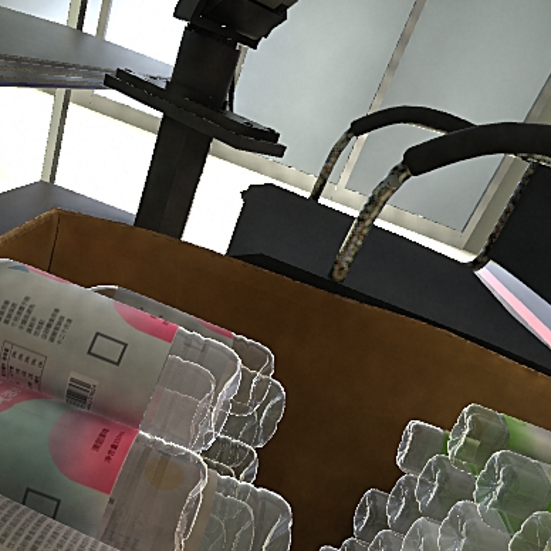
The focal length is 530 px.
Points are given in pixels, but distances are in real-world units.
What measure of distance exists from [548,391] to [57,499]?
1.664ft

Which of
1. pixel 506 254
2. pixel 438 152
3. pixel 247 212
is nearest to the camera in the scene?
pixel 438 152

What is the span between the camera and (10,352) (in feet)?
0.725

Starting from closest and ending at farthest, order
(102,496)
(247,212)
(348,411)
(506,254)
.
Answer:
(102,496), (348,411), (247,212), (506,254)

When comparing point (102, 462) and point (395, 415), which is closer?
point (102, 462)

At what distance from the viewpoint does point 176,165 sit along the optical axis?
0.587 metres

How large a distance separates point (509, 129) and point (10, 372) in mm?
465

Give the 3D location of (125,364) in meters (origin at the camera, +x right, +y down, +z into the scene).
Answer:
(-0.067, 0.040, 0.227)

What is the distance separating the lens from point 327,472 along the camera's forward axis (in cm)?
59.2

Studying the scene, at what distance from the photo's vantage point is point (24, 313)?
0.223m

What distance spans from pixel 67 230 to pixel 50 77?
0.556ft

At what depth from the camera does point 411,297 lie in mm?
664

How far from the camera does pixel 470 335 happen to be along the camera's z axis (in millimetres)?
581

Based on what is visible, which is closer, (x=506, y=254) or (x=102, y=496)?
(x=102, y=496)

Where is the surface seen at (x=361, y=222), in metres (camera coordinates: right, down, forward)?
(0.084, -0.051, 0.551)

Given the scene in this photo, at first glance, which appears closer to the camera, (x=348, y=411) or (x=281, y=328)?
(x=281, y=328)

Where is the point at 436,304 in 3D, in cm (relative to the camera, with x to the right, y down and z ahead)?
(20.0, 3.9, 68.8)

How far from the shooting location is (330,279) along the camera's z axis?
569mm

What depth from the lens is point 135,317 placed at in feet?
0.799

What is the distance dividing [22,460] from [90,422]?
33 mm

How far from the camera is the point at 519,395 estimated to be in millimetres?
560

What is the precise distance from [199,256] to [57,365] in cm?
27.2

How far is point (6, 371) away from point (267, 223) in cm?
54.5
